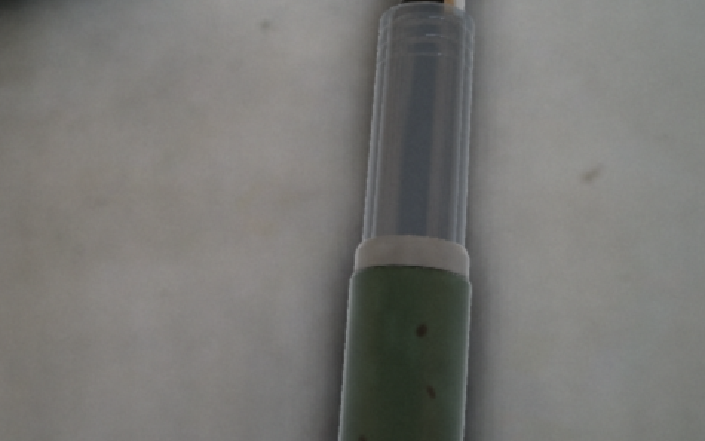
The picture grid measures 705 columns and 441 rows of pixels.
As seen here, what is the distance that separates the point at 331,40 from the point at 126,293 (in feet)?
0.121

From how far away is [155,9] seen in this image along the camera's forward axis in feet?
0.453

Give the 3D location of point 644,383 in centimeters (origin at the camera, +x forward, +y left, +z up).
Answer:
(12.0, -3.0, -1.7)

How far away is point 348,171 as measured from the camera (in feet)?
0.426

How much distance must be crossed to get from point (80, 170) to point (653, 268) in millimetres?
64

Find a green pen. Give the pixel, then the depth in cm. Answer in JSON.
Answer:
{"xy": [422, 92], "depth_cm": 11.9}

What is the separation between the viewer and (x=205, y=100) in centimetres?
13.4

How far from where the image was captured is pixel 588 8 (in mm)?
132

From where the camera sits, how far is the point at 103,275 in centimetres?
13.0

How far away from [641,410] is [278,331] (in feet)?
0.126

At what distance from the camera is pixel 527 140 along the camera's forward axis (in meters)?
0.128

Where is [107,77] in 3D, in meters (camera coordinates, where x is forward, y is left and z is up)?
(0.137, 0.029, 0.017)

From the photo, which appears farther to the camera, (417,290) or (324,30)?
(324,30)

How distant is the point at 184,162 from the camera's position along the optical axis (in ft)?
0.435

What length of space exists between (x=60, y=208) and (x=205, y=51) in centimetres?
2.5

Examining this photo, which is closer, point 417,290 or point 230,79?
point 417,290

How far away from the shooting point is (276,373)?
125mm
